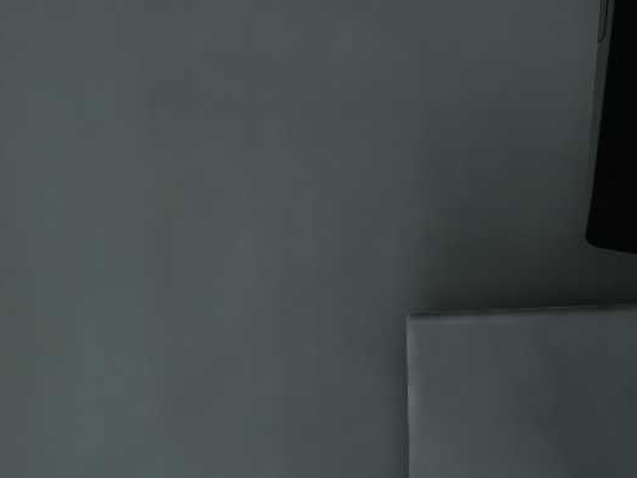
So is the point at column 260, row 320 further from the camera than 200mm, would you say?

yes

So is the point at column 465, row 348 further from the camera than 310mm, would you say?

yes

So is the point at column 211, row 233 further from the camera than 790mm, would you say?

no

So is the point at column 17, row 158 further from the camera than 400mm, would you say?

yes

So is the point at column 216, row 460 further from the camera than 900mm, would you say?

no

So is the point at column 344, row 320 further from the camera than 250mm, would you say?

yes

